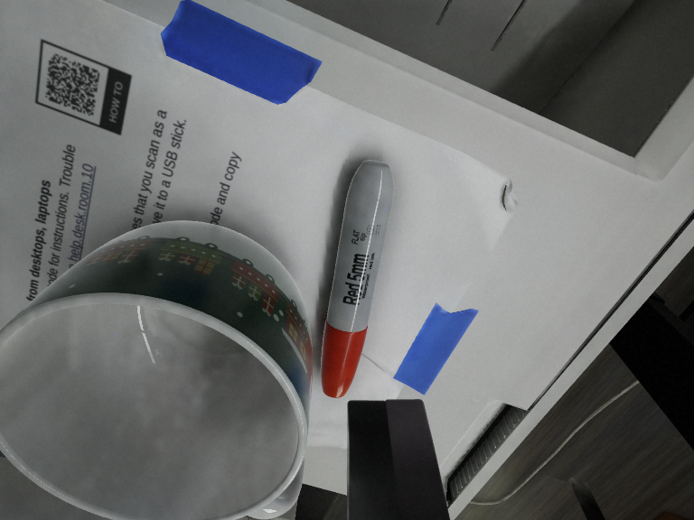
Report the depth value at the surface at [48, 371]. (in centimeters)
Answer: Roughly 20.0cm.
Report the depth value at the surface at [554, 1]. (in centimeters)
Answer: Roughly 25.1cm.
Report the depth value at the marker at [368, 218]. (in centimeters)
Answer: Roughly 20.9cm.
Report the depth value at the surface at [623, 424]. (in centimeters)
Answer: Roughly 167.0cm.
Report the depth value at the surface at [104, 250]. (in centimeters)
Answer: Roughly 17.7cm.
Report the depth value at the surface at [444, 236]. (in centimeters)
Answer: Roughly 23.2cm.
